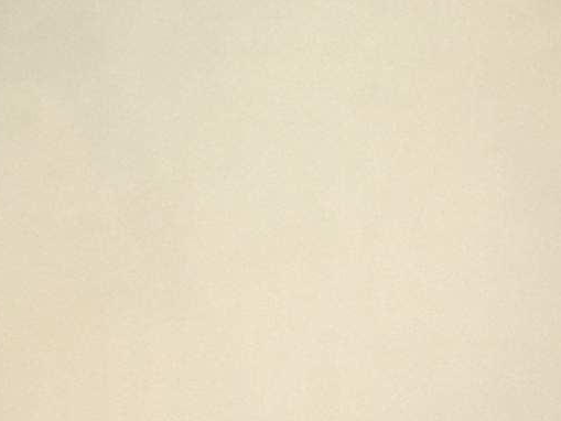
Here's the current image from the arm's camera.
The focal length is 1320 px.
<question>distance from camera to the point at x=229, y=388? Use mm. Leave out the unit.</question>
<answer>203</answer>
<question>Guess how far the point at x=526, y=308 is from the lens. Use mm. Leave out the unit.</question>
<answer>214</answer>
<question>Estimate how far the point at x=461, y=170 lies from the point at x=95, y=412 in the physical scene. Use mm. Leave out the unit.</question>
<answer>75</answer>
